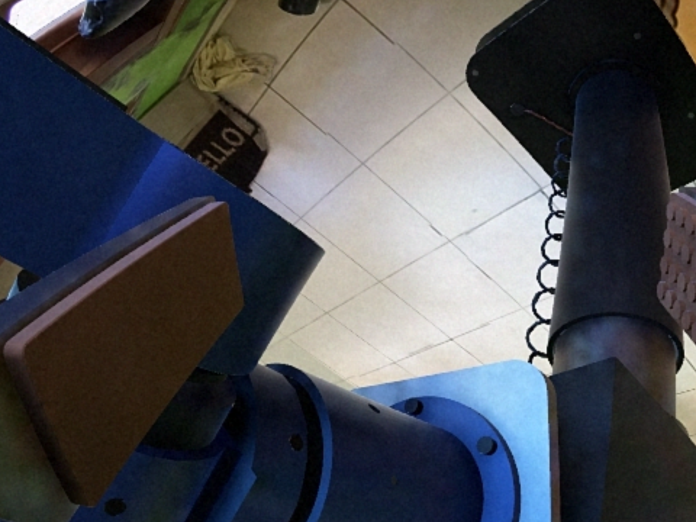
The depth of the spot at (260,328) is 149 mm.
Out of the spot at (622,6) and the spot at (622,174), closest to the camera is the spot at (622,174).
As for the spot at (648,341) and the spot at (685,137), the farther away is the spot at (685,137).
